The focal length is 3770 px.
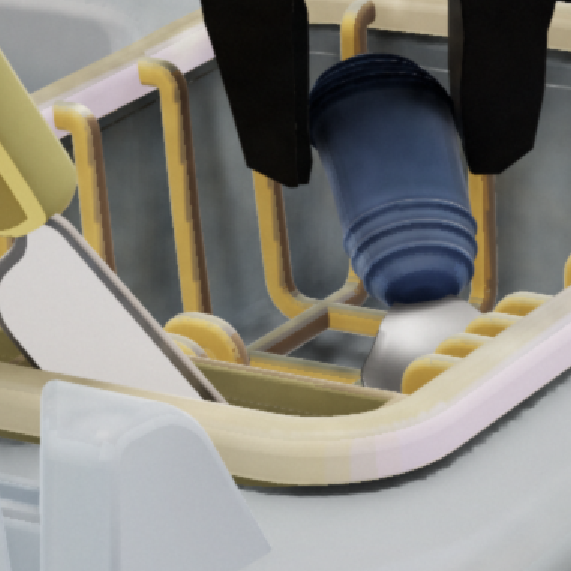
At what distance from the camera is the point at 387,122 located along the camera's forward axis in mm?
616

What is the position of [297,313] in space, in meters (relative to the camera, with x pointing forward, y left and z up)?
(0.677, -0.002, -0.005)

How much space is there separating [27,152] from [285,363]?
166 millimetres

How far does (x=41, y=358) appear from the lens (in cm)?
51.8

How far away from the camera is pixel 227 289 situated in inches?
26.89

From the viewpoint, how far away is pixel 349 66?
0.644 m

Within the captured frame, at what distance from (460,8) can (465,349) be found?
109 millimetres

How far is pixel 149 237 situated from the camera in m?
0.661

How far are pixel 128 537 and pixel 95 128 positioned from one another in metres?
0.181

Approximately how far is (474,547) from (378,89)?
0.563ft

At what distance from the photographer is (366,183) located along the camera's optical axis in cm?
60.4

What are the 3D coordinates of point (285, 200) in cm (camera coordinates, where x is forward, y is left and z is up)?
(69.0, 0.0, 1.6)

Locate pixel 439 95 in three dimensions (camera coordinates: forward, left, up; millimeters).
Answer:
(631, -26, 32)

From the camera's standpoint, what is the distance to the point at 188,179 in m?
0.648

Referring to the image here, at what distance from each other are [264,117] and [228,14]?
0.76 inches

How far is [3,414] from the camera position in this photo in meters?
0.509

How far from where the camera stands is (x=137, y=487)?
45.3 centimetres
